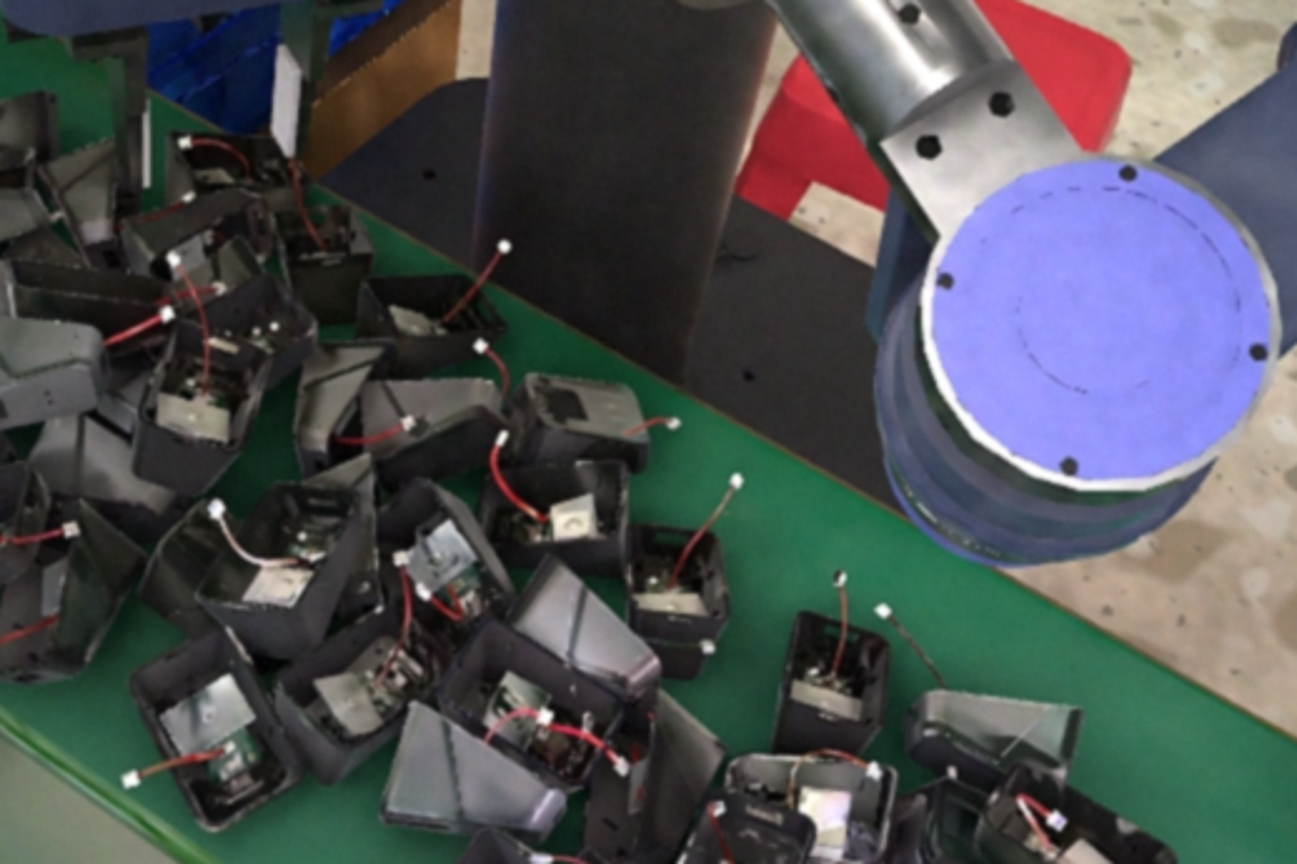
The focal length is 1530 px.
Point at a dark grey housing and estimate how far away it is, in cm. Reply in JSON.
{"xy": [487, 785], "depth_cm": 54.1}
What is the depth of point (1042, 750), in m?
0.59
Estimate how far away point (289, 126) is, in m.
0.64
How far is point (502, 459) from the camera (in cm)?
68.0
